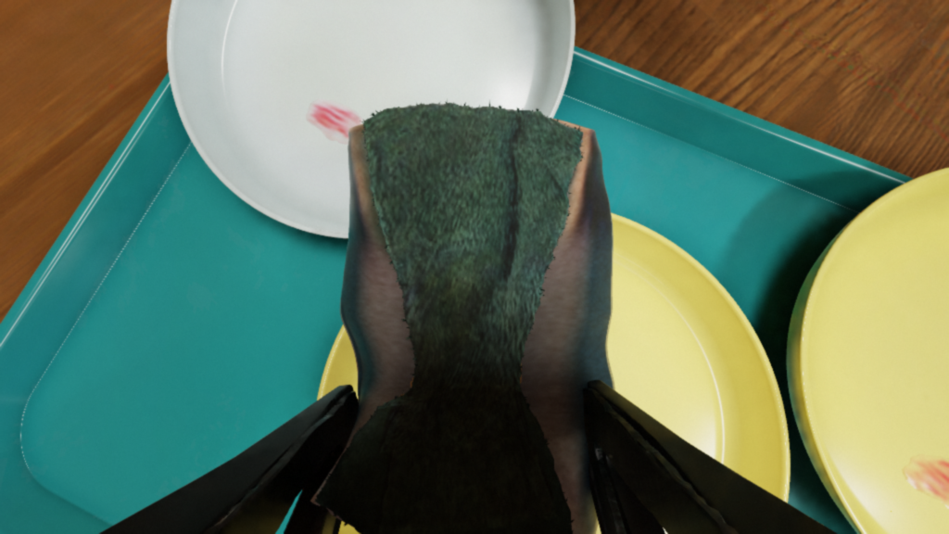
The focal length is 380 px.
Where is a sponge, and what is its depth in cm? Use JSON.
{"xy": [494, 402], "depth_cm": 7.8}
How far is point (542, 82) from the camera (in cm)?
18.0
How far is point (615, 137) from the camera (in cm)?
19.4
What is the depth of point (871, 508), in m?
0.148
